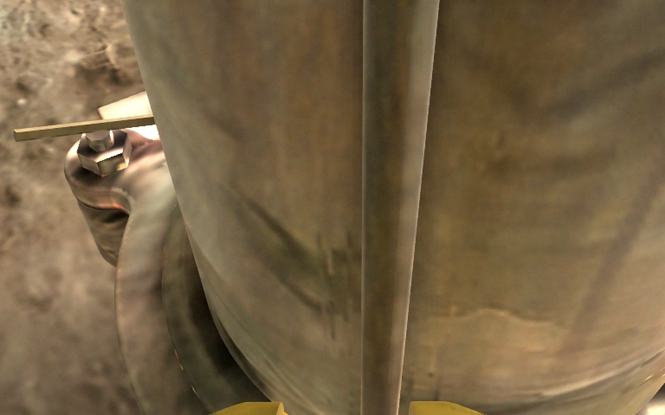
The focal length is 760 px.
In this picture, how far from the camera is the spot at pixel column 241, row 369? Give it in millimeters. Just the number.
153
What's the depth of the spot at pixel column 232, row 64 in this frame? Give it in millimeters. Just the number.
78
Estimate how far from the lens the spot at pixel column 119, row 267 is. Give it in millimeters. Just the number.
174
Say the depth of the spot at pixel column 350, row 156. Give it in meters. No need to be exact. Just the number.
0.08
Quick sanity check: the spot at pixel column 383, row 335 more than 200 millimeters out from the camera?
No.
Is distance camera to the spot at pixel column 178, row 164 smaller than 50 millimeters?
No.
